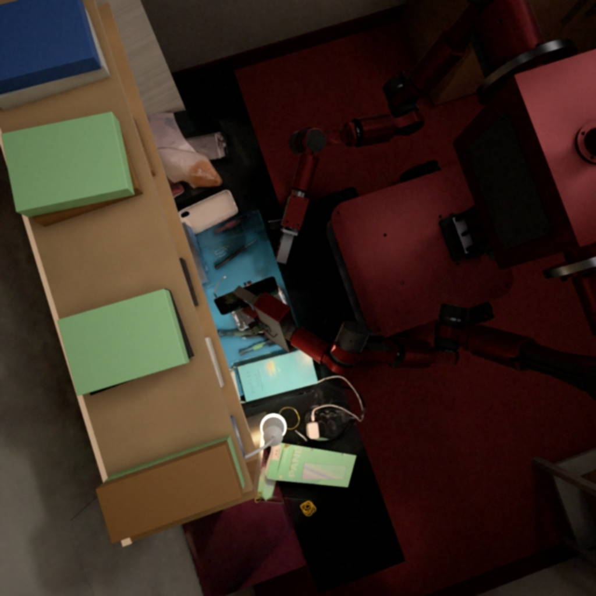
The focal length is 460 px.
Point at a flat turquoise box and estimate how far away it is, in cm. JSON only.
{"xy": [258, 372], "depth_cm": 124.4}
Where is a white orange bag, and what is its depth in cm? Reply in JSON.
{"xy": [187, 164], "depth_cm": 127.3}
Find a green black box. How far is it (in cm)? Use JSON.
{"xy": [112, 358], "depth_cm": 58.9}
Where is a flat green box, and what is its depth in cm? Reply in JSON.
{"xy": [291, 462], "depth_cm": 123.3}
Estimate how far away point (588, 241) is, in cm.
74.2
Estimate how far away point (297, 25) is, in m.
1.97
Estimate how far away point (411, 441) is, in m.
2.03
